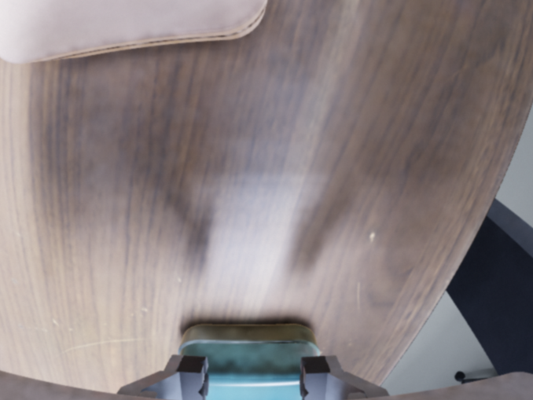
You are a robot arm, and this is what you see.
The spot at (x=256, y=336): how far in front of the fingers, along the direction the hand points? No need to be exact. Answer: 0.05 meters
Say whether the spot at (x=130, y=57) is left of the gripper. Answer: yes
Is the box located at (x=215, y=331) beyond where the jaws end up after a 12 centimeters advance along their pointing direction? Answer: no
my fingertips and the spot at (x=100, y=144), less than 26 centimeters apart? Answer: yes
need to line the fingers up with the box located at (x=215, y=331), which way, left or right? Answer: left
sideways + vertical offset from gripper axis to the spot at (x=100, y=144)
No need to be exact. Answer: 0.07 meters to the left / 0.10 meters up
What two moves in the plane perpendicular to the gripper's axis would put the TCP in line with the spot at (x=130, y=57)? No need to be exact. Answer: 0.05 meters to the left / 0.13 meters up
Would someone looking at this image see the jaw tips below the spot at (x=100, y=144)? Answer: yes
